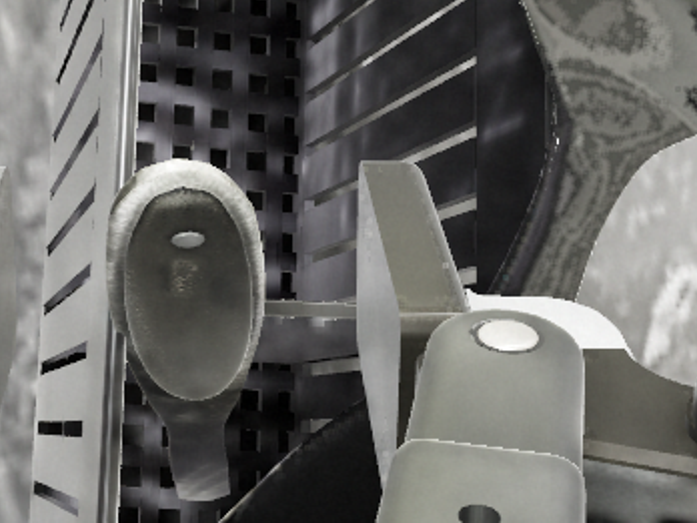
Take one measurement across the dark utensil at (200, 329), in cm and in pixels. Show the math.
Real size ≈ 1.8 cm
Edges: (114, 329), (260, 329)
Size in pixels = 260 - 114 = 146 px
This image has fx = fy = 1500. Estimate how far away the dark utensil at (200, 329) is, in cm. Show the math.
Distance = focal length * real size / size in pixels = 1500 * 1.8 / 146 = 18.5 cm
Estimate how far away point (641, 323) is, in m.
0.320
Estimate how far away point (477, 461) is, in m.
0.091
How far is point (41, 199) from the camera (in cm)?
29.5
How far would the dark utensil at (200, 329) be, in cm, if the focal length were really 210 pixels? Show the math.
Distance = focal length * real size / size in pixels = 210 * 1.8 / 146 = 2.6 cm
